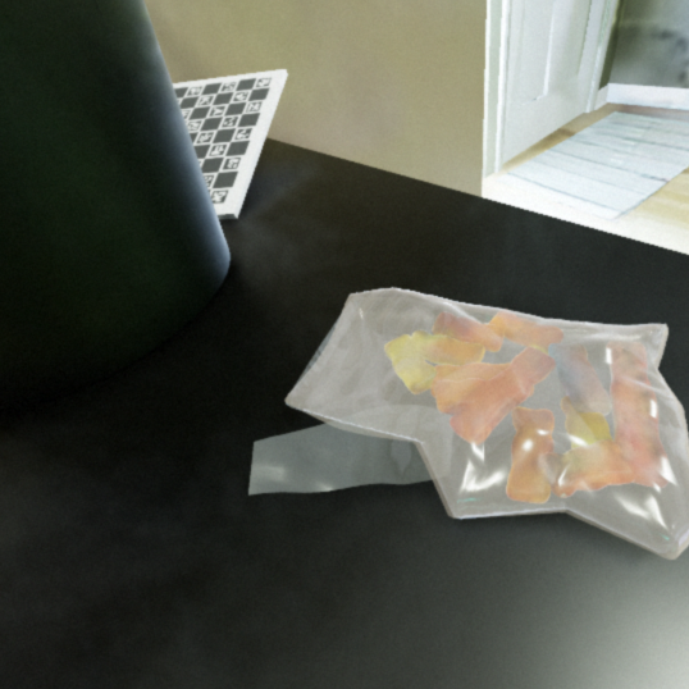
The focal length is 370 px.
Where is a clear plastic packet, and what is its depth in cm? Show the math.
Location: (544, 384)
Edges: (474, 517), (506, 308)
Size in pixels = √((506 - 474)² + (517 - 308)²) = 211 px
Real size ≈ 7.7 cm
Distance = focal length × real size / size in pixels = 370 × 7.7 / 211 = 13.5 cm
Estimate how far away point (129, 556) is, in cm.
12.8
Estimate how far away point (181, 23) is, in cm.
49.2
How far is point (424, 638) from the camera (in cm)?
10.2
